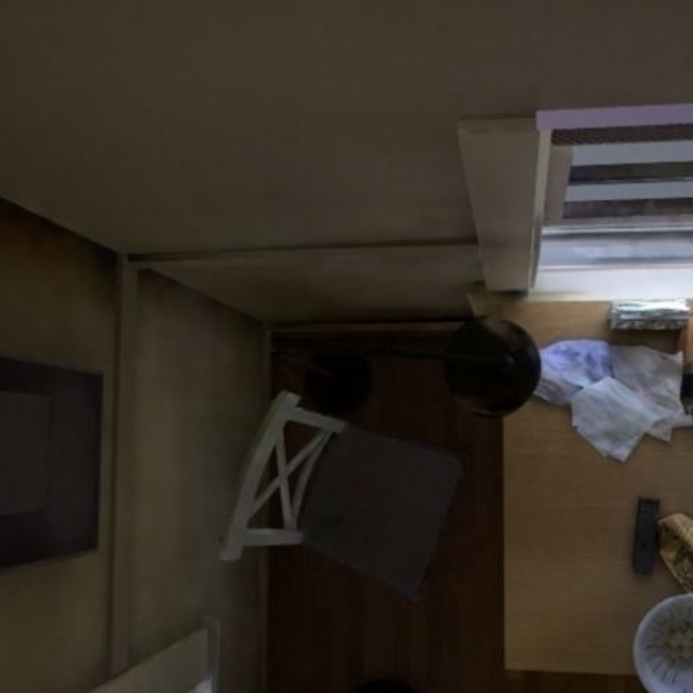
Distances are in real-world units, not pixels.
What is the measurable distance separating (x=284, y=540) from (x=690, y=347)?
1169 mm

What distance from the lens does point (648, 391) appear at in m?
2.44

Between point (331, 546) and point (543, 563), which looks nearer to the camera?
point (543, 563)

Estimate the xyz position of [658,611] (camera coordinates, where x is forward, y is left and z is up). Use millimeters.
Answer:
(2260, -694, -590)

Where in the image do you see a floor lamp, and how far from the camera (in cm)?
(490, 389), 195.7 cm

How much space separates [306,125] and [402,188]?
36.0 cm

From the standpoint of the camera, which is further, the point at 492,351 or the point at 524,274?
the point at 524,274

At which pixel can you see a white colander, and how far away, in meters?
(666,689), 2.292 meters

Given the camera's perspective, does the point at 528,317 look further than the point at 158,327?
Yes

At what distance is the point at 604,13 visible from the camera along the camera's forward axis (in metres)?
0.99

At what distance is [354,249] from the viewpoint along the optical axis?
207.3cm

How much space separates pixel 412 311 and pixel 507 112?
1885 mm

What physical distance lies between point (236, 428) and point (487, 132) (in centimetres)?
187.2

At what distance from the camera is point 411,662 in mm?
3237

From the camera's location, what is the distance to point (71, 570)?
189.9cm

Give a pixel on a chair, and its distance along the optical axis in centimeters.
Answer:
[379, 500], 284.1 centimeters

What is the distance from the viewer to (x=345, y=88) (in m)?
1.19

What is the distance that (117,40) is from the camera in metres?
1.03

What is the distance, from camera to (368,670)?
10.685 feet

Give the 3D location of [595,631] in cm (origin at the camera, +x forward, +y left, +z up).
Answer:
(242.5, -59.6, -68.1)
